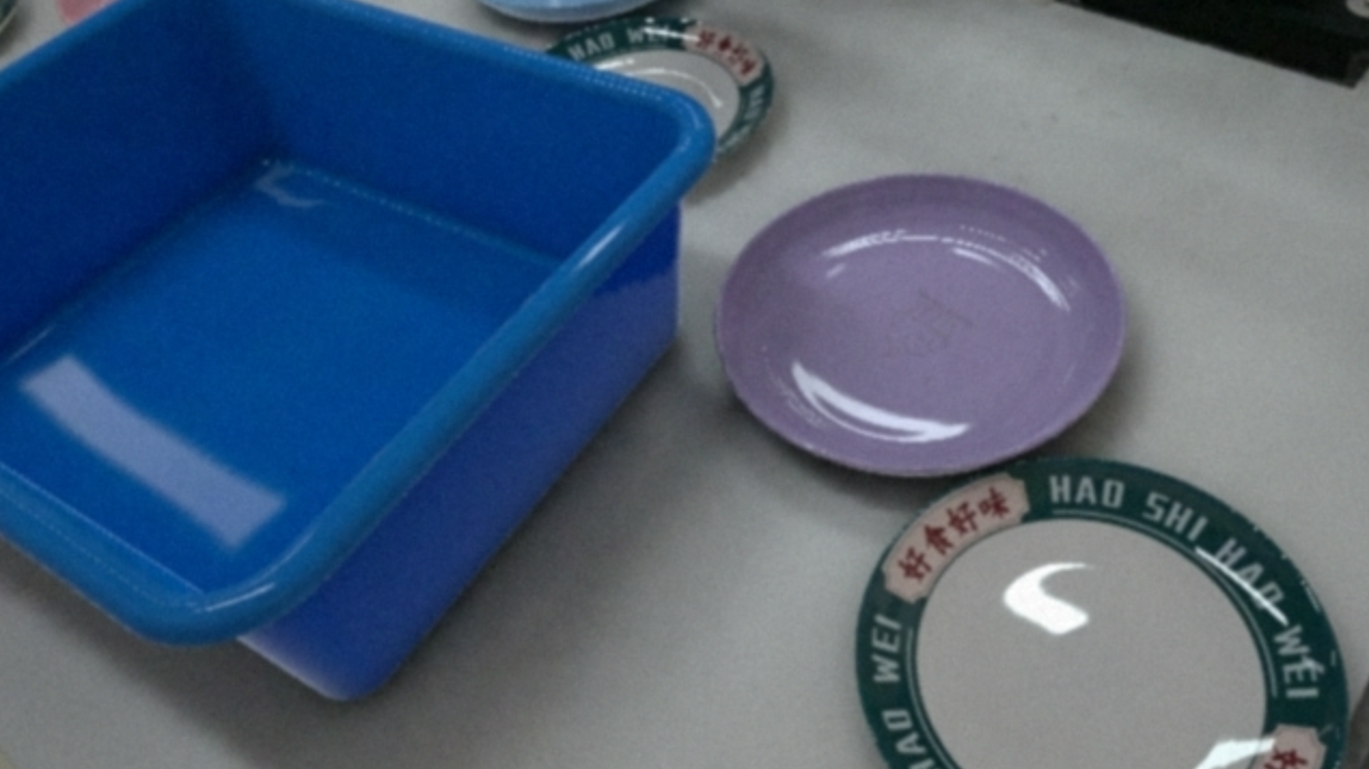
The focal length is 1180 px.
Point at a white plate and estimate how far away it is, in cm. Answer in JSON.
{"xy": [1074, 709], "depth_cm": 44.9}
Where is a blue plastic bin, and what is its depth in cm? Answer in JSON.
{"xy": [330, 218], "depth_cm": 70.4}
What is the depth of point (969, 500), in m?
0.508
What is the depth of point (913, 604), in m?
0.482
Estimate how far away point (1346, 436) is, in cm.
52.8
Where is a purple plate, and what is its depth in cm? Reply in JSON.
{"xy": [928, 343], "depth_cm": 58.4}
